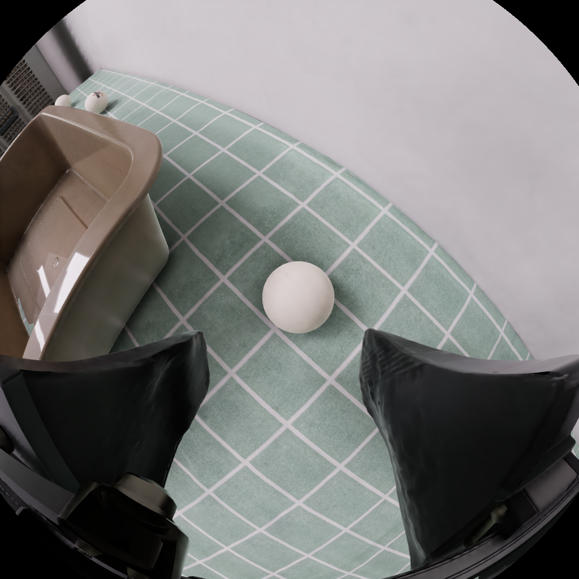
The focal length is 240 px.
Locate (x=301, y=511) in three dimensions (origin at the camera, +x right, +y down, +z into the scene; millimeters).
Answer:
(8, 153, 118)

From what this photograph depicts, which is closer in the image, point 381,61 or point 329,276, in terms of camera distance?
point 381,61

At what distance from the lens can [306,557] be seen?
105 mm

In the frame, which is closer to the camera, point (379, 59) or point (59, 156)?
point (379, 59)

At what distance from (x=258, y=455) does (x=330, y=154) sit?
235 millimetres

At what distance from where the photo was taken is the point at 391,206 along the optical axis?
6.76 inches

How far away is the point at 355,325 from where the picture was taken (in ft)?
0.500

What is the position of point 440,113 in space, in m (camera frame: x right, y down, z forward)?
(0.081, -0.095, 0.090)

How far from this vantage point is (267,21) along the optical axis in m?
0.094

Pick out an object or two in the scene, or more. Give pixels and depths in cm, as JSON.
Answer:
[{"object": "white table tennis ball", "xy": [288, 293], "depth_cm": 11.7}]

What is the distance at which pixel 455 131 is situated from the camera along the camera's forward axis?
0.300ft

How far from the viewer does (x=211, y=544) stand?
0.107 metres

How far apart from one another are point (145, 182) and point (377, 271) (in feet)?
0.480

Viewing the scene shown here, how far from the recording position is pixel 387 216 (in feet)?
0.556

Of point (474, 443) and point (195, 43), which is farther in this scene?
point (195, 43)

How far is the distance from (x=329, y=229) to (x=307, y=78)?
0.116m

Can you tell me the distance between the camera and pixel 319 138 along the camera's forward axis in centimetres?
17.7

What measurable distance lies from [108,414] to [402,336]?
16.1 cm
